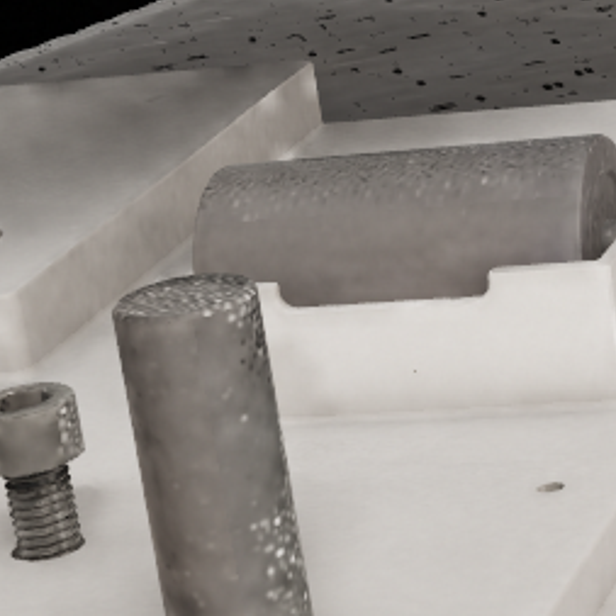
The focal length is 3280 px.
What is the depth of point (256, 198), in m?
0.469
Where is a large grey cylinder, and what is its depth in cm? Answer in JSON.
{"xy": [298, 222], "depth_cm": 46.4}
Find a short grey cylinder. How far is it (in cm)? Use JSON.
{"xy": [234, 514], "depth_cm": 35.0}
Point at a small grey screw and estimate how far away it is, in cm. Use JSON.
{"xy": [37, 493], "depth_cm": 39.6}
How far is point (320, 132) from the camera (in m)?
0.640
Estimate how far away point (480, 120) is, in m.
0.631
